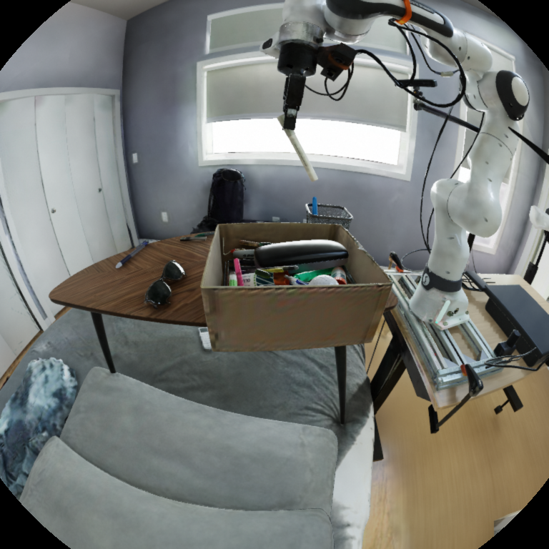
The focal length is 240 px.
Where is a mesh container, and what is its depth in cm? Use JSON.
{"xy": [312, 215], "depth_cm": 47.0}
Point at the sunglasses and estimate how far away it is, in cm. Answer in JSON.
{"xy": [154, 295], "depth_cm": 35.8}
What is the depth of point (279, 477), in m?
0.372
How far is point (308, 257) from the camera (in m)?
0.363
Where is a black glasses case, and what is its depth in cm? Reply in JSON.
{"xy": [312, 251], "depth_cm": 37.0}
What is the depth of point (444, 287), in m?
0.509
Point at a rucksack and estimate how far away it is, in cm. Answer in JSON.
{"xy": [228, 197], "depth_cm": 199.6}
